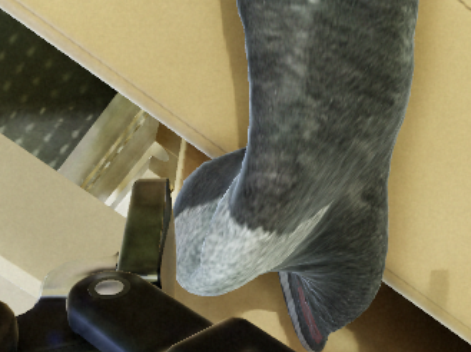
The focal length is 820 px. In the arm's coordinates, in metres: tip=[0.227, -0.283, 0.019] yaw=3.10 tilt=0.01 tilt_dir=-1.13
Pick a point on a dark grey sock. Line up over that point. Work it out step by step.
Dark grey sock: pixel (312, 219)
Where the gripper would land: (343, 105)
Gap right in the picture: about -0.007 m
Gap up in the picture: about -0.034 m
Picture right, in the arm's axes = (cos(yaw), sin(yaw)) = (cos(3.10), sin(3.10)) = (-0.999, 0.042)
Picture up, in the arm's axes = (-sin(yaw), cos(yaw)) = (-0.042, -0.999)
Move = gap right * picture right + gap up * picture up = -0.007 * (-0.999, 0.042) + (-0.034) * (-0.042, -0.999) = (0.008, 0.034) m
Target = tip + move = (0.227, -0.283) + (0.008, 0.034) = (0.235, -0.249) m
Distance to move = sqrt(0.008^2 + 0.034^2) = 0.035 m
Lined up before moving (within 0.02 m)? 0.035 >= 0.02, so no
